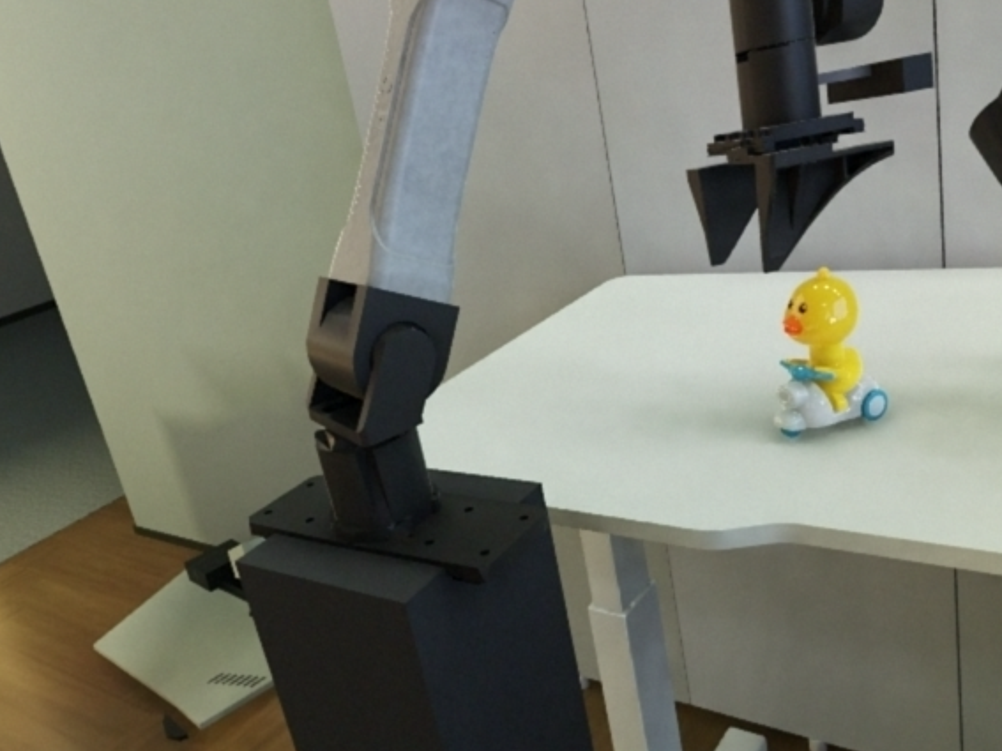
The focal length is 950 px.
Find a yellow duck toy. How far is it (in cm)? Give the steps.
Pixel: (827, 324)
Edge pixels: (802, 281), (833, 424)
Size in pixels = √((833 - 802)² + (424 - 281)²) = 146 px
Physical size ≈ 11.2 cm
Depth = focal length × physical size / size in pixels = 950 × 11.2 / 146 = 72.9 cm
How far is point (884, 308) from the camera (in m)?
0.964
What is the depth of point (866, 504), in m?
0.622
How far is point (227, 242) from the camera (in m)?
1.938
